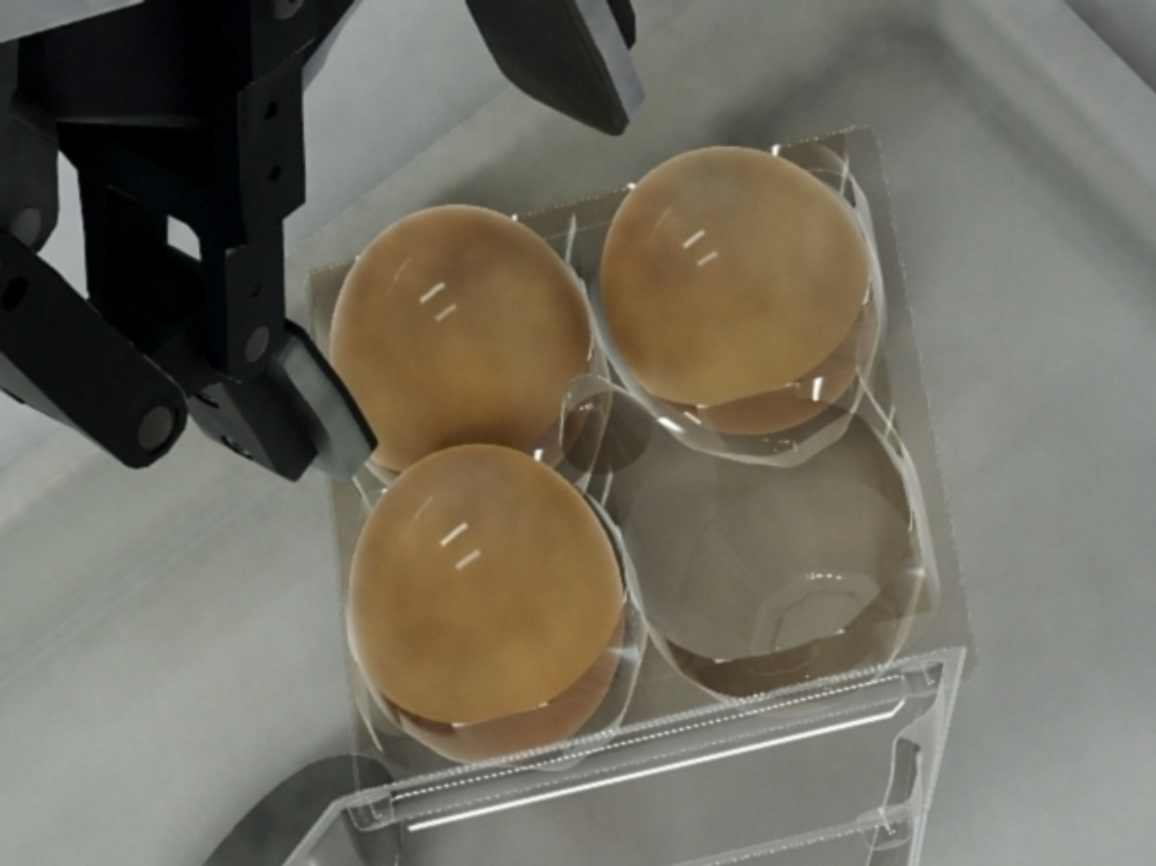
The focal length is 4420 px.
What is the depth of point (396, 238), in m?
0.730
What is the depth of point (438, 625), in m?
0.703
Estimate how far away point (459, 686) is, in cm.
70.9
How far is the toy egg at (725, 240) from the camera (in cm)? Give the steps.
Physical size ≈ 4.1 cm
Endpoints: (702, 148), (763, 391)
Apparent size = √((763 − 702)² + (391 − 148)²) = 251 px
Distance = focal length × physical size / apparent size = 4420 × 4.1 / 251 = 72.2 cm
